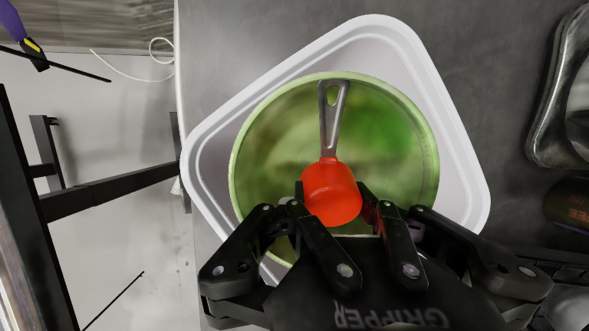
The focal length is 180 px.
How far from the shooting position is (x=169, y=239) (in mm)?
1163

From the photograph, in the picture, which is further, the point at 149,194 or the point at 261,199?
the point at 149,194

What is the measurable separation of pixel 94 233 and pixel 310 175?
5.574 ft

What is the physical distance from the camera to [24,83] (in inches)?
38.50

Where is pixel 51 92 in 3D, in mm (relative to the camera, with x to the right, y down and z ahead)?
(-1355, -409, 988)

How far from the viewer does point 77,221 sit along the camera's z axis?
1129 millimetres

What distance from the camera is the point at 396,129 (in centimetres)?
14.1

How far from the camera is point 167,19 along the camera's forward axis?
0.932 meters

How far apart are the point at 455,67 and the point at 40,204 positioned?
0.706 metres

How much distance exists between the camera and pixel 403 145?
143mm

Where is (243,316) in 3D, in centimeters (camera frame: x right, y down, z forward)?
(-2.0, 5.8, 6.8)

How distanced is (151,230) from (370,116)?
148.1cm

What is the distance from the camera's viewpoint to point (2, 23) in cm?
36.3

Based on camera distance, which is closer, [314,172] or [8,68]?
[314,172]

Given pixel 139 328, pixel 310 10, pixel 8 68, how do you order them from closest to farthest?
pixel 310 10, pixel 8 68, pixel 139 328

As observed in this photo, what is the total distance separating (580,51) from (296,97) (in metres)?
0.286

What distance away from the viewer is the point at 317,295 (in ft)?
0.209
